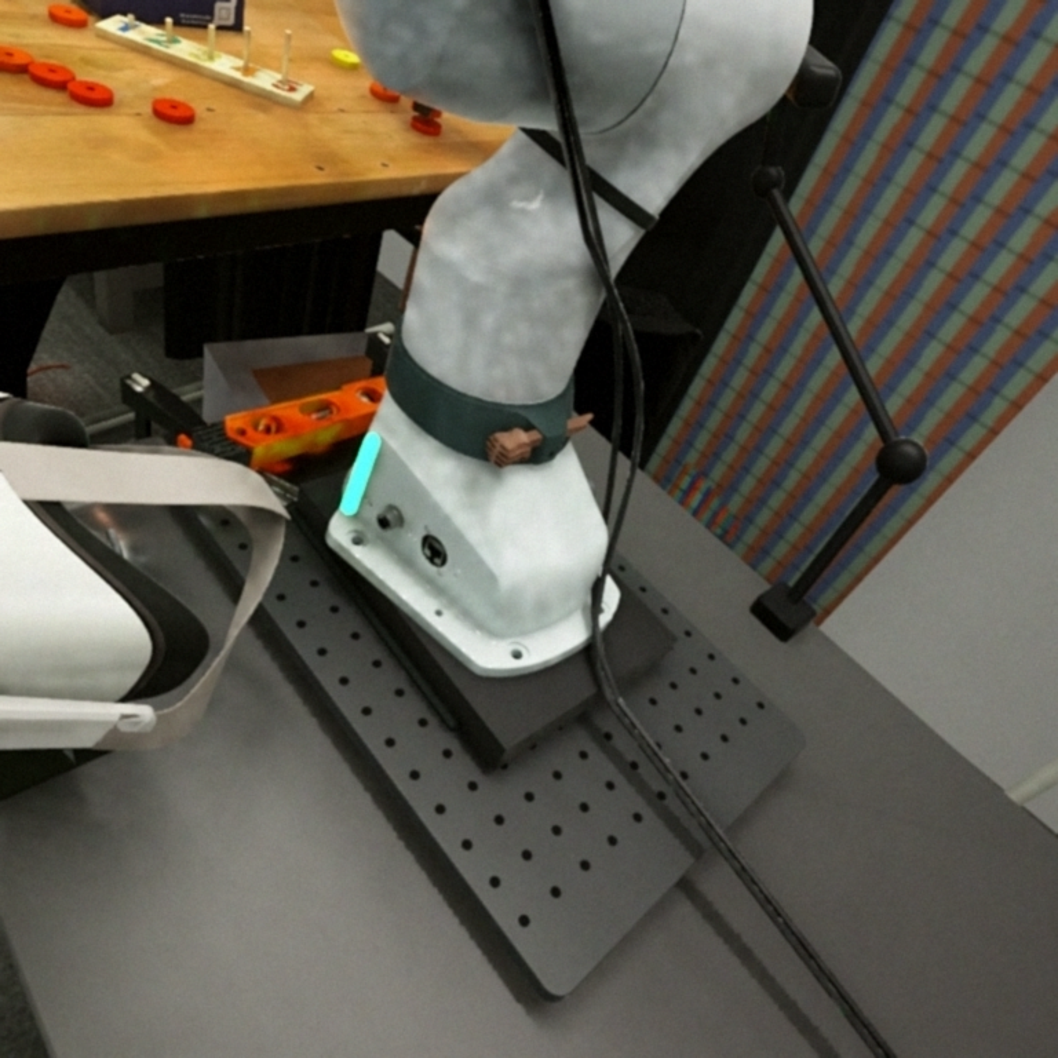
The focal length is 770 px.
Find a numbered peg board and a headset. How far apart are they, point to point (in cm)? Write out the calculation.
Numbered peg board: pixel (185, 51), depth ≈ 81.9 cm
Headset: pixel (91, 660), depth ≈ 31.8 cm
Offset in the image plane ≈ 59.2 cm
Depth offset = 81.9 − 31.8 = 50.1 cm
Straight-line distance = √(offset in the image plane² + depth offset²) = √(59.2² + 50.1²) = 77.6 cm
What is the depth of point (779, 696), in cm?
63.5
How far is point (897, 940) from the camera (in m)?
0.51
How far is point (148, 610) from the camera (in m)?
0.34
